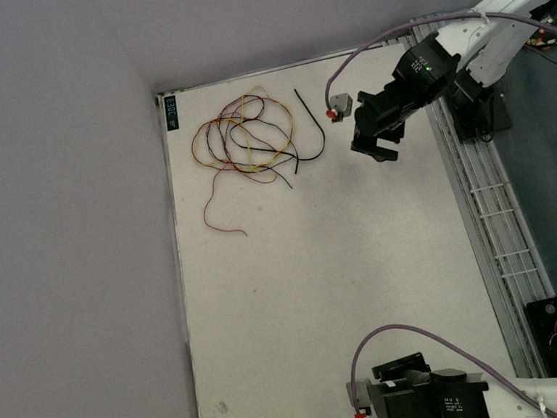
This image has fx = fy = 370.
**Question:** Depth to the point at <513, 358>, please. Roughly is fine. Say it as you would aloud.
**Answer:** eighty-four centimetres

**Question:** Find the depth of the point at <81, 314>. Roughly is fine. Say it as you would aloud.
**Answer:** fifty-two centimetres

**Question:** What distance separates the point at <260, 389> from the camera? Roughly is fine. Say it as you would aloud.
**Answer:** eighty-five centimetres

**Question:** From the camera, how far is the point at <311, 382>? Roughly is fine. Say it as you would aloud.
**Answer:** eighty-four centimetres

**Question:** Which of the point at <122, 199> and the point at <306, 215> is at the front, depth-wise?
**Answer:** the point at <122, 199>

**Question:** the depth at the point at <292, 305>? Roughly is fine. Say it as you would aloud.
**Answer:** eighty-nine centimetres

